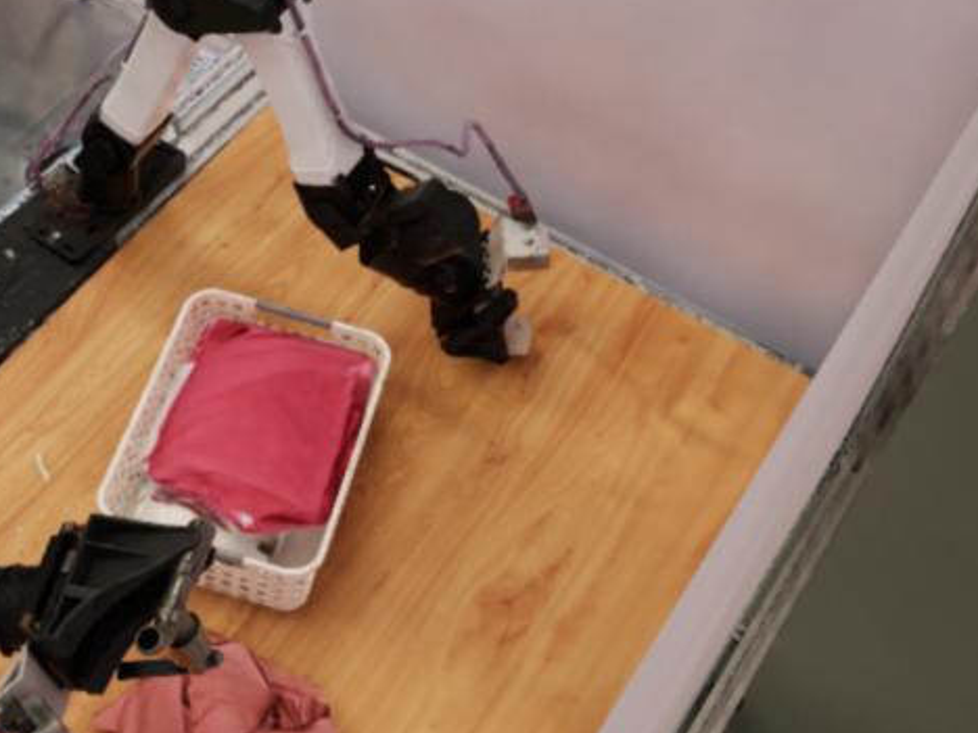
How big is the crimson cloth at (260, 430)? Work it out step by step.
Actual span ≈ 19.0 cm
Edges: (165, 399), (351, 461)
Span in pixels = sqrt((351 - 165)^2 + (461 - 399)^2) = 196 px
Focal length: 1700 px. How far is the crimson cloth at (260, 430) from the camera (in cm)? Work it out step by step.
Depth = focal length * actual span / span in pixels = 1700 * 19.0 / 196 = 164.8 cm
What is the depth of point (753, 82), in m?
1.670
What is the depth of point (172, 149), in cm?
191.3
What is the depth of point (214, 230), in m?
1.857
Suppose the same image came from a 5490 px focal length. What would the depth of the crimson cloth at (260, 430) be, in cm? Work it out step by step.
Depth = focal length * actual span / span in pixels = 5490 * 19.0 / 196 = 532.2 cm
